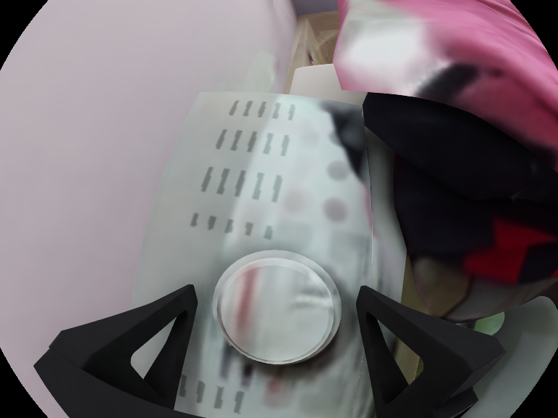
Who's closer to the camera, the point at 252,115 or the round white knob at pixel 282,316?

the round white knob at pixel 282,316

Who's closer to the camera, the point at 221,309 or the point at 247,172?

the point at 221,309

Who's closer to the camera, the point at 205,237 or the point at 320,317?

the point at 320,317

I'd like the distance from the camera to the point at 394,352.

roughly 4 inches

